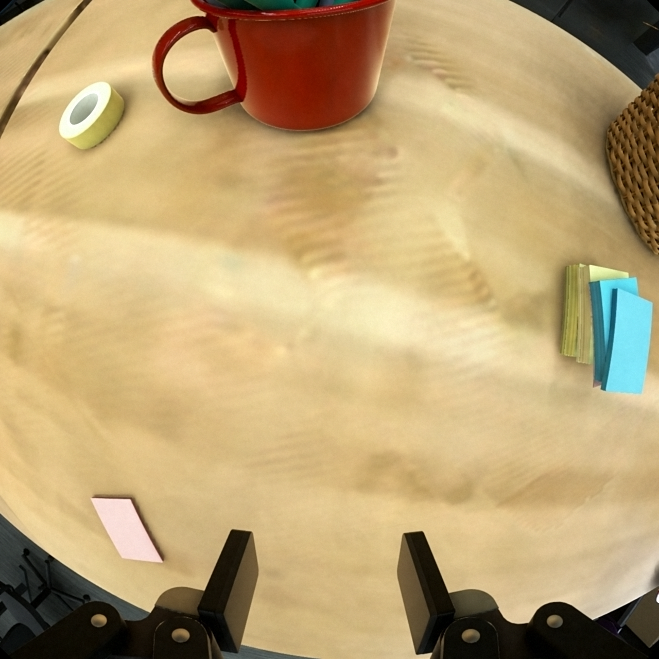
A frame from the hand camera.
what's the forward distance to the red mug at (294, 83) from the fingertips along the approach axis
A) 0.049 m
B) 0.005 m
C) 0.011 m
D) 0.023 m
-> D)
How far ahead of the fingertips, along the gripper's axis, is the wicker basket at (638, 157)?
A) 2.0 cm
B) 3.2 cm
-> B)
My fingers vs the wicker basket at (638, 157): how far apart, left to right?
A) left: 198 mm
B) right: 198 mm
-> B)
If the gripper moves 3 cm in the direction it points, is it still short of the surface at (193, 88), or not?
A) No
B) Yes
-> B)
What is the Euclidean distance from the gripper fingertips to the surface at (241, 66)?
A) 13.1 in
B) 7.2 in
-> B)
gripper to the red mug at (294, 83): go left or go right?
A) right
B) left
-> B)
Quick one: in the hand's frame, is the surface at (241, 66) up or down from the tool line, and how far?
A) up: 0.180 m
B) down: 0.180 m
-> A)
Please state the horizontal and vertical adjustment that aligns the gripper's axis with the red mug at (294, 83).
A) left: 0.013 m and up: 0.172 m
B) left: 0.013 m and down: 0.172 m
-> A)
